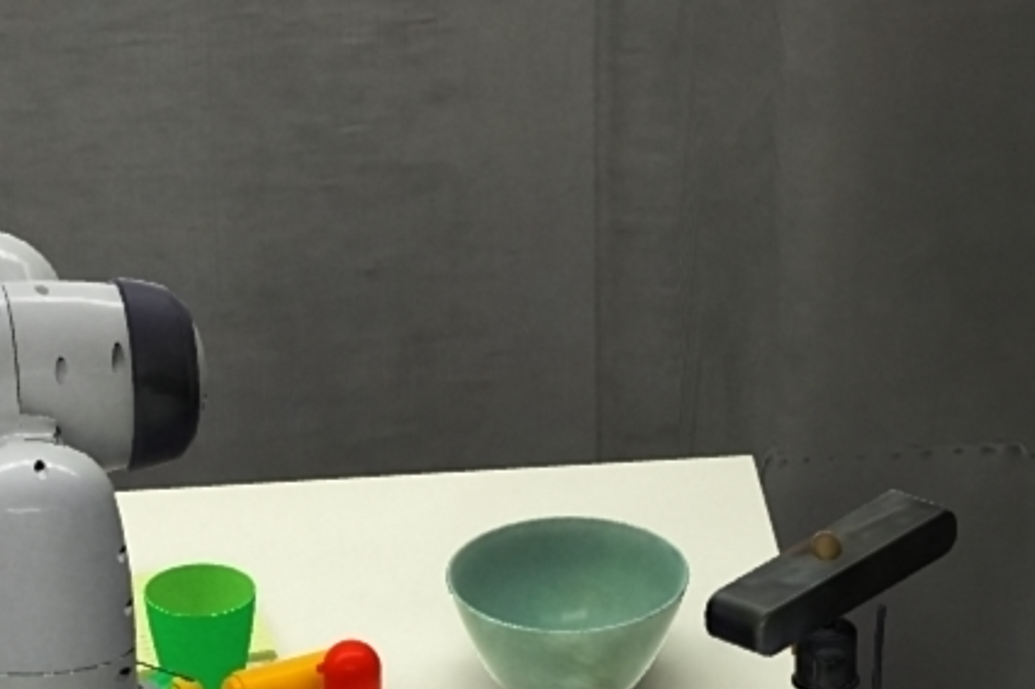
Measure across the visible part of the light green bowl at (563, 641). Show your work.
True size ≈ 14.8 cm
Edge pixels: (458, 614), (677, 614)
Size in the image = 677 - 458 = 219 px
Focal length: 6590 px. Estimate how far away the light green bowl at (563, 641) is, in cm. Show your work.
Depth = focal length × true size / size in the image = 6590 × 14.8 / 219 = 445.4 cm
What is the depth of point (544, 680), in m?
4.466
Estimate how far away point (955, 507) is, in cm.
517.4
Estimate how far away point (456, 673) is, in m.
4.560
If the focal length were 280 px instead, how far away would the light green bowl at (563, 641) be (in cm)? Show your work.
Depth = focal length × true size / size in the image = 280 × 14.8 / 219 = 18.9 cm
